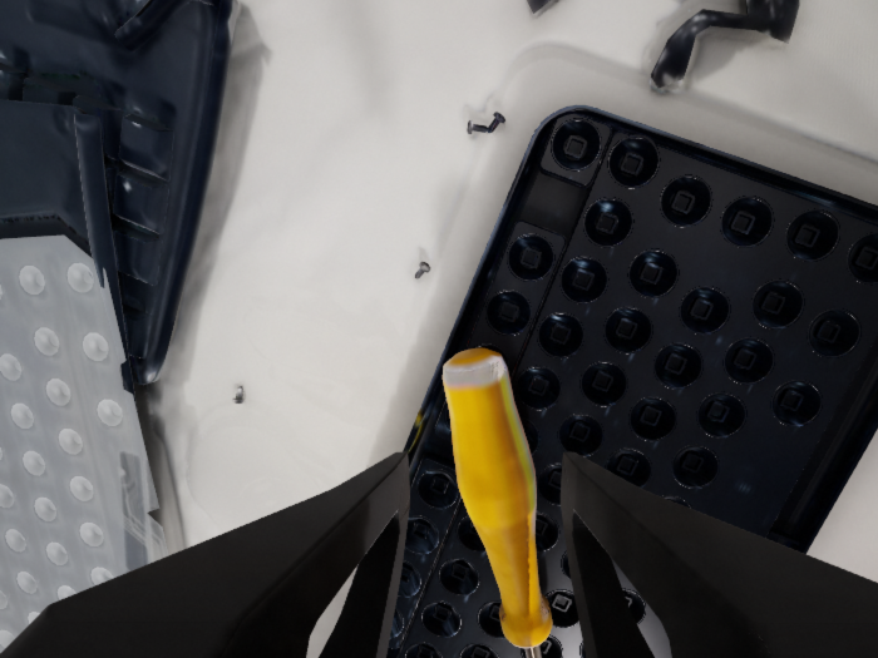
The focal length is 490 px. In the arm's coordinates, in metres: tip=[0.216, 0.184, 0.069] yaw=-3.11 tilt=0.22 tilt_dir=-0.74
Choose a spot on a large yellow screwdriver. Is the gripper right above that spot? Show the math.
Large yellow screwdriver: pixel (488, 483)
Going straight down, the gripper lands at: (498, 437)
Error right in the picture ≈ -0.003 m
Error up in the picture ≈ -0.013 m
Picture right, in the arm's axes = (cos(yaw), sin(yaw)) = (cos(-3.11), sin(-3.11)) = (-1.000, -0.032)
Picture up, in the arm's axes = (-sin(yaw), cos(yaw)) = (0.032, -1.000)
Move = error right × picture right + error up × picture up = -0.003 × (-1.000, -0.032) + (-0.013) × (0.032, -1.000) = (0.003, 0.013) m
Target = tip + move = (0.216, 0.184) + (0.003, 0.013) = (0.219, 0.197) m
Length of the move = √(0.003² + 0.013²) = 0.013 m
Lined up (within 0.02 m)? 0.013 < 0.02, so yes
